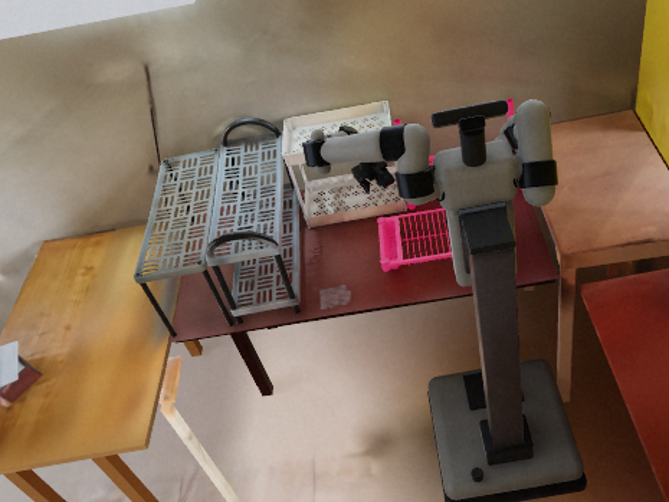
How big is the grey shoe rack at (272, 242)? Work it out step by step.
Physical span ≈ 68.2 cm
Opposite edges: (250, 118), (253, 313)
Apparent span = √((253 - 250)² + (313 - 118)²) = 195 px
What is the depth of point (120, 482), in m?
2.234
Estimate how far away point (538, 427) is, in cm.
235.0
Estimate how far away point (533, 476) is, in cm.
223.9
